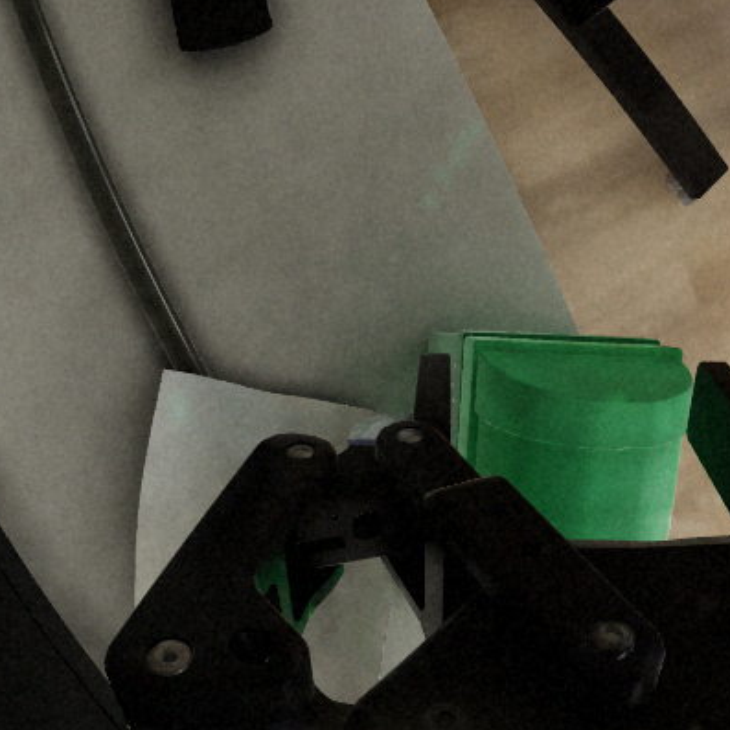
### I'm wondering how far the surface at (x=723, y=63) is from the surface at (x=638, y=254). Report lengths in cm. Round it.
35

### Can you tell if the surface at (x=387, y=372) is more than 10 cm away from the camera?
Yes

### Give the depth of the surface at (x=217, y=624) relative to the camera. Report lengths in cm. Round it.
8

